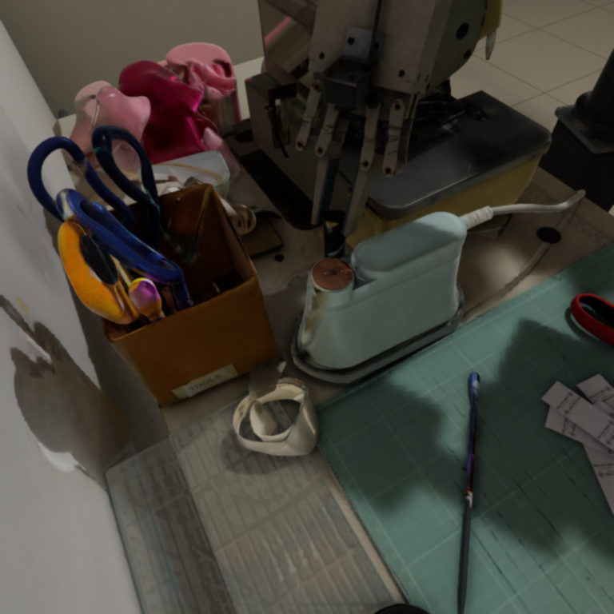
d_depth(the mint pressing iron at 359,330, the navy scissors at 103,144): 5 cm.
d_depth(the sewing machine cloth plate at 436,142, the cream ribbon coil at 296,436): 10 cm.
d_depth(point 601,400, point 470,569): 6 cm.
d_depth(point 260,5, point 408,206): 10 cm.
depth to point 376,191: 41 cm.
